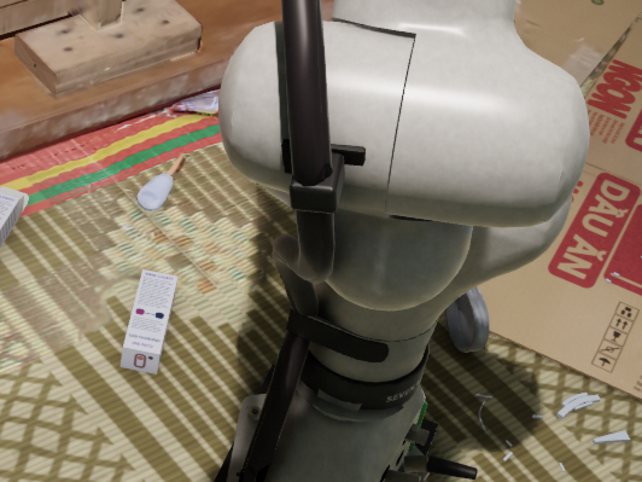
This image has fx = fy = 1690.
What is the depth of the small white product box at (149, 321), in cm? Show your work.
Physical size ≈ 3.7 cm
Edge pixels: (130, 317), (167, 326)
Size in pixels = √((167 − 130)² + (326 − 317)²) = 38 px
Distance = focal length × physical size ÷ size in pixels = 1690 × 3.7 ÷ 38 = 164.6 cm
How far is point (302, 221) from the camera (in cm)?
100.1
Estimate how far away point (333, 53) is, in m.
0.982
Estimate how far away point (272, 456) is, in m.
1.452
